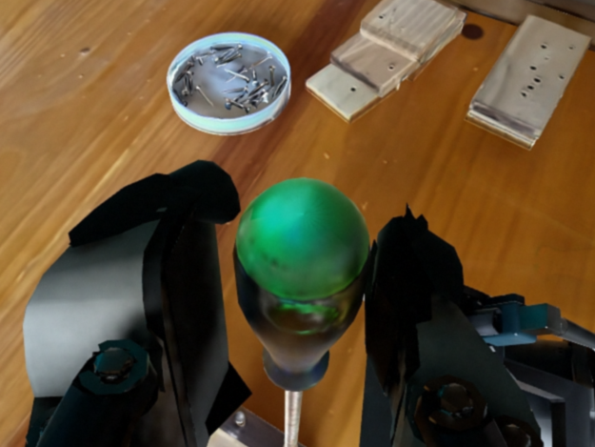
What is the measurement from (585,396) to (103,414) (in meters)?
0.185

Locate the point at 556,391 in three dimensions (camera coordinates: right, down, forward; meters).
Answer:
(0.085, 0.055, 0.193)

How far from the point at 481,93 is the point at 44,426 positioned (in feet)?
1.209

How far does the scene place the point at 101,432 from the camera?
6.8cm

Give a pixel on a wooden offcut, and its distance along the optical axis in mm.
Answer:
(335,81), 428 mm

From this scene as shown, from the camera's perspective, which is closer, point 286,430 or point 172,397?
point 172,397

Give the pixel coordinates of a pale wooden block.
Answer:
(525, 104)

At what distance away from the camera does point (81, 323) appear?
0.271ft

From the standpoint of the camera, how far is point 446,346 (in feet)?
0.324

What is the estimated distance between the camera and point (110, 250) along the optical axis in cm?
8.5

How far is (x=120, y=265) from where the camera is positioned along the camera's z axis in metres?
0.084

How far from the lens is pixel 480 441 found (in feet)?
0.245

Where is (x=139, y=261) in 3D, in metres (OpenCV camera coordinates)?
(-0.023, 0.005, 0.084)

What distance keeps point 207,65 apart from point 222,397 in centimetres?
36.3

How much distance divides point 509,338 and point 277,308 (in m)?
0.089

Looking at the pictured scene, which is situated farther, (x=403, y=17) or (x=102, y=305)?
(x=403, y=17)

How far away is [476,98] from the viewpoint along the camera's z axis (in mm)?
392

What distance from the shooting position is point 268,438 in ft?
0.973

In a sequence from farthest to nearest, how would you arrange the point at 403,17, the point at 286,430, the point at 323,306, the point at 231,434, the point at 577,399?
the point at 403,17, the point at 231,434, the point at 286,430, the point at 577,399, the point at 323,306
